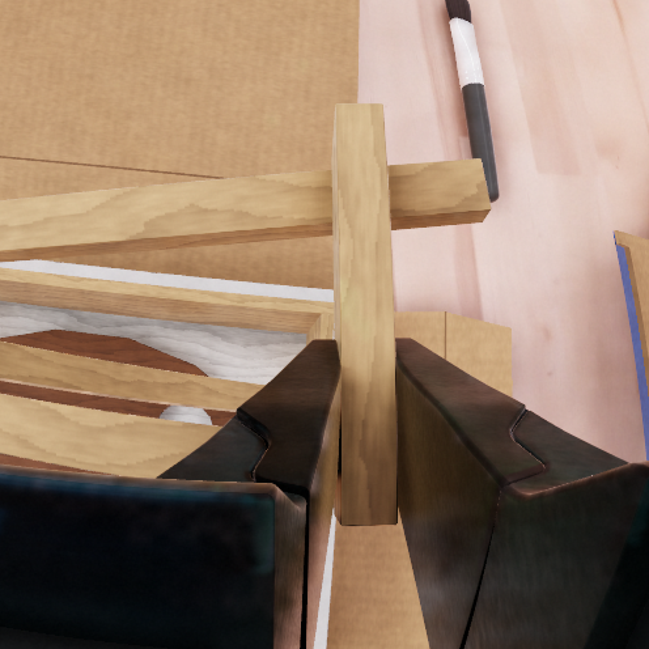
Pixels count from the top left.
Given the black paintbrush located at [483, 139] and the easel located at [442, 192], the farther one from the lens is the black paintbrush.
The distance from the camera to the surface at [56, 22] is 0.270 m.
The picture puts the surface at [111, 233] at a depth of 0.120 m.
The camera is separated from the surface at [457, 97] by 0.347 m.
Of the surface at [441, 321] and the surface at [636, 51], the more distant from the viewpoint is the surface at [636, 51].
